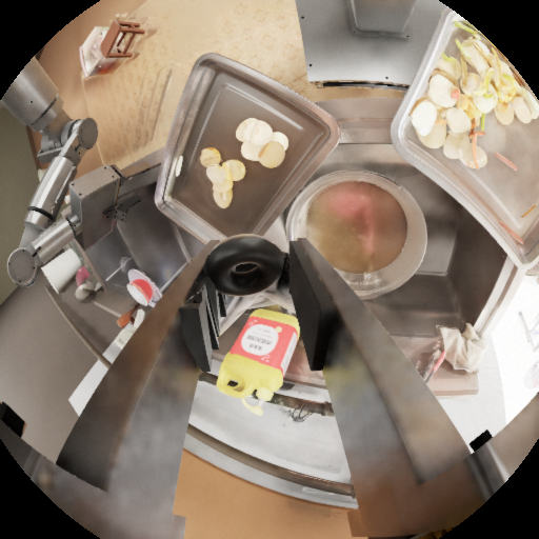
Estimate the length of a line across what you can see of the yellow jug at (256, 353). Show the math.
Physical size ≈ 13.8 cm
Edges: (232, 345), (288, 365)
Size in the image = √((288 − 232)² + (365 − 345)²) = 59 px
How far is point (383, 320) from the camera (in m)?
0.501
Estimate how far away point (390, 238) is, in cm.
52.8
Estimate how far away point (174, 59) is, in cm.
85.5
